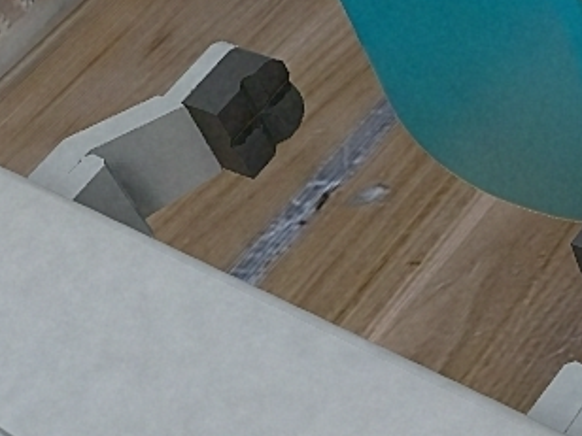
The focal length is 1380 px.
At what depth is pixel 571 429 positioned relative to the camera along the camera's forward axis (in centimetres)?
17.6

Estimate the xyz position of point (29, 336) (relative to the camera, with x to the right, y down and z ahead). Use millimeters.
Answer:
(-40, 18, 212)

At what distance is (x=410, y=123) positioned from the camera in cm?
25.1

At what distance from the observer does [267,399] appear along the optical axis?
0.187 meters

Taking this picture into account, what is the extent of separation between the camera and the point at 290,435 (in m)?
0.181

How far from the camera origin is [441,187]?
607mm

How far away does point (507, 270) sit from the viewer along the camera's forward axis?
0.559m

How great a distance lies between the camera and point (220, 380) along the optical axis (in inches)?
7.55

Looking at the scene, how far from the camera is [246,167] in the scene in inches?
10.02

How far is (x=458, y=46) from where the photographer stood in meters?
0.221
